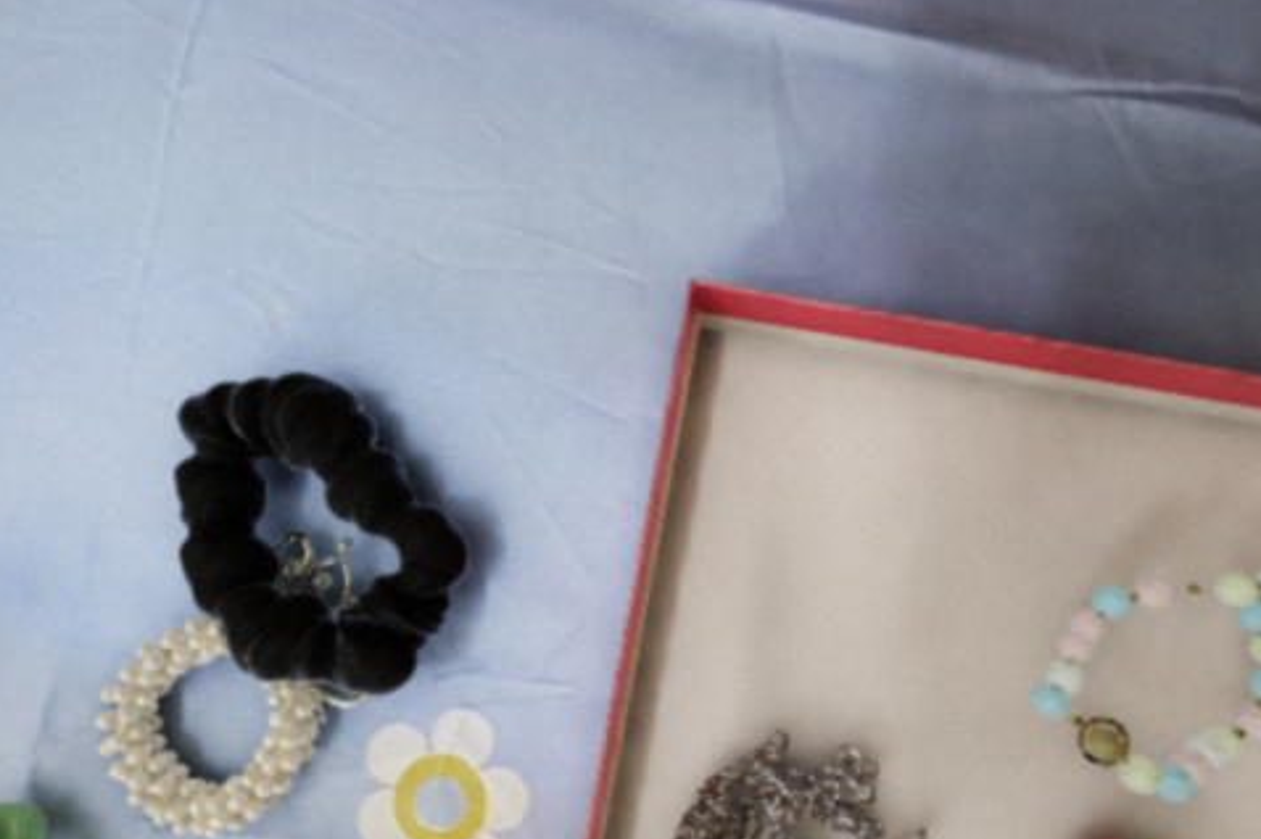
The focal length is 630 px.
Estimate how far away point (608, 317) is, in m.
0.181
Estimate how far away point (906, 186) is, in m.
0.178
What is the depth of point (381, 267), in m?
0.181
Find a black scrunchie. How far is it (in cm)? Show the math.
Position in the image: (275, 626)
Endpoints: (191, 395), (411, 679)
Size in the image = √((411 - 191)² + (679 - 395)²) = 359 px
Actual size ≈ 9.2 cm
Depth = focal length · actual size / size in the image = 630 · 9.2 / 359 = 16.1 cm
